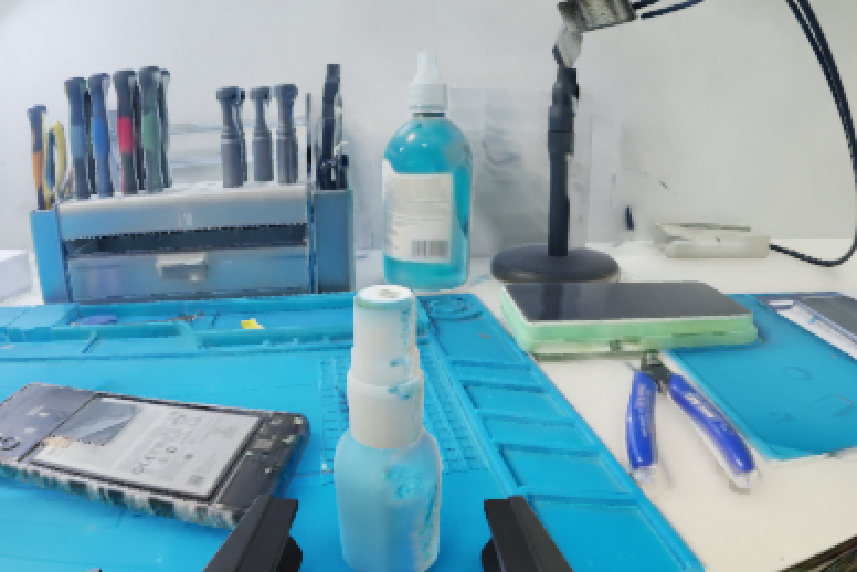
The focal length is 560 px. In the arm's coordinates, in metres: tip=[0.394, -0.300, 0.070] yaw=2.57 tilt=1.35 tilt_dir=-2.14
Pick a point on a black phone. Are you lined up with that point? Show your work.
Black phone: at (630, 303)
Where the gripper would land if lowered straight down: (392, 560)
Gap right in the image ≈ 0.149 m
Gap up in the image ≈ 0.188 m
Image right, in the arm's axes = (cos(yaw), sin(yaw)) = (cos(2.57), sin(2.57)) = (-0.841, 0.541)
Image up, in the arm's axes = (-sin(yaw), cos(yaw)) = (-0.541, -0.841)
Move = gap right × image right + gap up × image up = 0.149 × (-0.841, 0.541) + 0.188 × (-0.541, -0.841) = (-0.227, -0.077) m
New position = tip + move = (0.394, -0.300) + (-0.227, -0.077) = (0.167, -0.377) m
Length of the move = √((-0.227)² + (-0.077)²) = 0.240 m
Lined up (within 0.02 m)? 0.240 ≥ 0.02, so no
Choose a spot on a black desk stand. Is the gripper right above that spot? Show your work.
Black desk stand: at (577, 16)
Where the gripper would land if lowered straight down: (392, 560)
Gap right in the image ≈ 0.135 m
Gap up in the image ≈ 0.282 m
Image right, in the arm's axes = (cos(yaw), sin(yaw)) = (cos(2.57), sin(2.57)) = (-0.841, 0.541)
Image up, in the arm's axes = (-sin(yaw), cos(yaw)) = (-0.541, -0.841)
Move = gap right × image right + gap up × image up = 0.135 × (-0.841, 0.541) + 0.282 × (-0.541, -0.841) = (-0.266, -0.164) m
New position = tip + move = (0.394, -0.300) + (-0.266, -0.164) = (0.128, -0.464) m
Length of the move = √((-0.266)² + (-0.164)²) = 0.312 m
Lined up (within 0.02 m)? 0.312 ≥ 0.02, so no
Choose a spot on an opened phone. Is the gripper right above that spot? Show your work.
Opened phone: at (188, 440)
Where the gripper would land if lowered straight down: (392, 560)
Gap right in the image ≈ -0.087 m
Gap up in the image ≈ 0.056 m
Image right, in the arm's axes = (cos(yaw), sin(yaw)) = (cos(2.57), sin(2.57)) = (-0.841, 0.541)
Image up, in the arm's axes = (-sin(yaw), cos(yaw)) = (-0.541, -0.841)
Move = gap right × image right + gap up × image up = -0.087 × (-0.841, 0.541) + 0.056 × (-0.541, -0.841) = (0.043, -0.094) m
New position = tip + move = (0.394, -0.300) + (0.043, -0.094) = (0.437, -0.394) m
Length of the move = √(0.043² + (-0.094)²) = 0.103 m
Lined up (within 0.02 m)? 0.103 ≥ 0.02, so no
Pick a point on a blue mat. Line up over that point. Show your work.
Blue mat: at (763, 394)
Where the gripper would land if lowered straight down: (392, 560)
Gap right in the image ≈ 0.199 m
Gap up in the image ≈ 0.096 m
Image right, in the arm's axes = (cos(yaw), sin(yaw)) = (cos(2.57), sin(2.57)) = (-0.841, 0.541)
Image up, in the arm's axes = (-sin(yaw), cos(yaw)) = (-0.541, -0.841)
Move = gap right × image right + gap up × image up = 0.199 × (-0.841, 0.541) + 0.096 × (-0.541, -0.841) = (-0.219, 0.027) m
New position = tip + move = (0.394, -0.300) + (-0.219, 0.027) = (0.175, -0.273) m
Length of the move = √((-0.219)² + 0.027²) = 0.221 m
Lined up already (within 0.02 m)? 0.221 ≥ 0.02, so no
